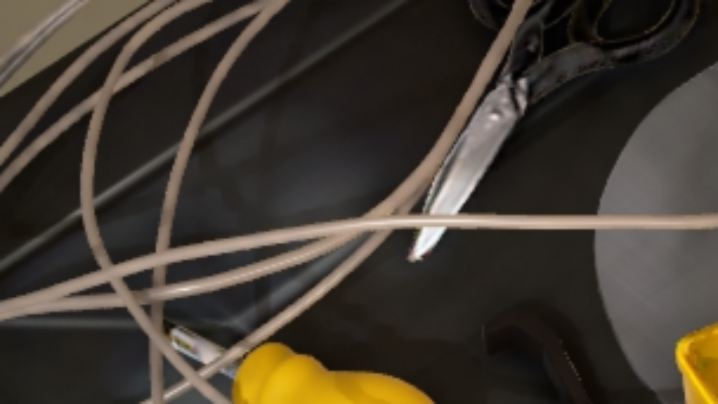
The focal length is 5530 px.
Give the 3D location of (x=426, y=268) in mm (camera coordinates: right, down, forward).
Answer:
(18, 17, 1460)

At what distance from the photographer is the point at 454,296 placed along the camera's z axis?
1.453 meters

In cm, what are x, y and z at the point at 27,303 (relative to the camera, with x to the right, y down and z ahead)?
(-7.9, 2.4, 131.1)

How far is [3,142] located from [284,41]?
0.083 metres

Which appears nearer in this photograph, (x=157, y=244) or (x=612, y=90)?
(x=157, y=244)

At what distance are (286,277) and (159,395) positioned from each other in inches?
3.95

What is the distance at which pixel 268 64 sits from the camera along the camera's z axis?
151.3 cm

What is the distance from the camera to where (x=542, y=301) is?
1450 mm

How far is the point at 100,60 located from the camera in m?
1.518

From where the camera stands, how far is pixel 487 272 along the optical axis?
4.782 feet

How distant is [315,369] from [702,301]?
0.353 feet

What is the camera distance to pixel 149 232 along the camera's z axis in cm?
147.5

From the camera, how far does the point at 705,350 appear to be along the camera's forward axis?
4.538 ft

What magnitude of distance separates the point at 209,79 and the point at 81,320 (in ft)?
0.298

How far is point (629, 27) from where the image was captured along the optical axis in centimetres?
151.4

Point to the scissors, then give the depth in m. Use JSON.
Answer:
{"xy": [516, 79], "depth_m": 1.492}
